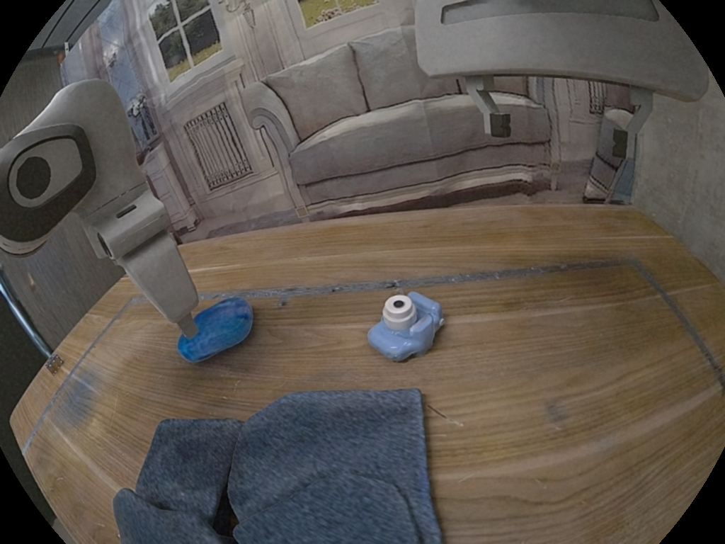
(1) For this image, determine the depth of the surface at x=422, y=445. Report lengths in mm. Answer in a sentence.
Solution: From the viewpoint of this photo, the surface at x=422, y=445 is 181 millimetres away.
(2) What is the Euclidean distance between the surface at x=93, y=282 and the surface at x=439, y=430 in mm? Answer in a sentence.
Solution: The surface at x=93, y=282 and the surface at x=439, y=430 sit about 2121 millimetres from each other.
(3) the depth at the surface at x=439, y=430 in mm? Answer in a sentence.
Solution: The range from the camera to the surface at x=439, y=430 is 204 millimetres.
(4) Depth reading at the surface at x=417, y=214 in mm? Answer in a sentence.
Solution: The z-distance from the camera to the surface at x=417, y=214 is 571 millimetres.
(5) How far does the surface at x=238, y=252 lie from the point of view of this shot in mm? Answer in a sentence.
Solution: The z-distance from the camera to the surface at x=238, y=252 is 580 millimetres.
